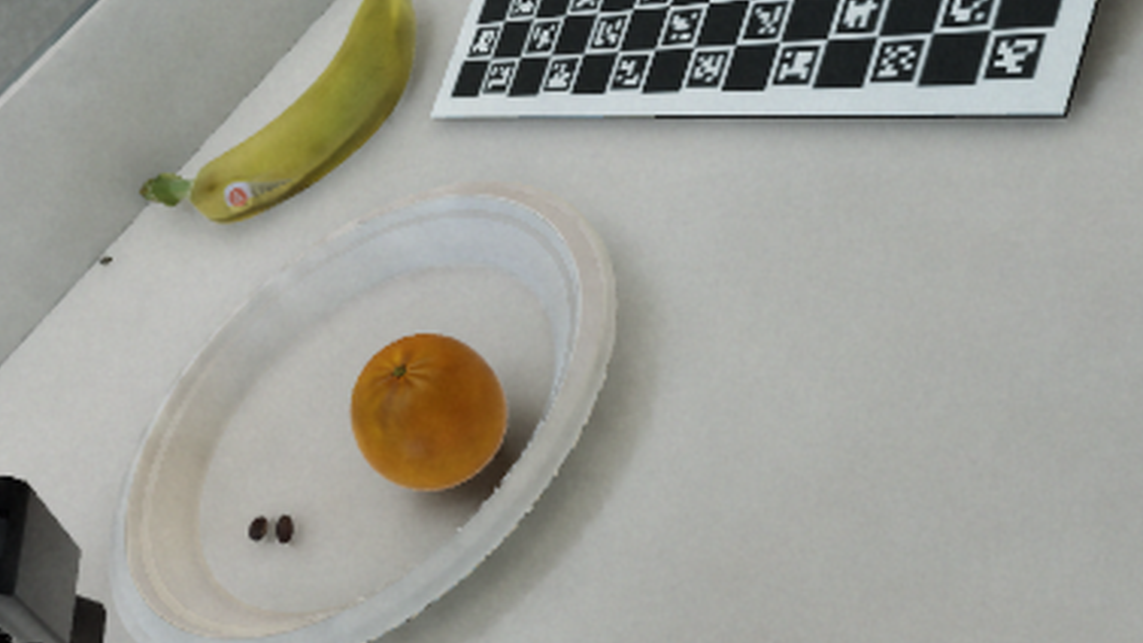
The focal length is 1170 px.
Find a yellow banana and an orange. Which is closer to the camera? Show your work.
Yellow banana: pixel (310, 153), depth ≈ 59.8 cm
Orange: pixel (435, 392), depth ≈ 37.2 cm
Depths: 37.2 < 59.8
Answer: orange
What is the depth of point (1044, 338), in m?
0.315
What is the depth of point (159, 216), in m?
0.691
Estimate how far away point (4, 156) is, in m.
0.654
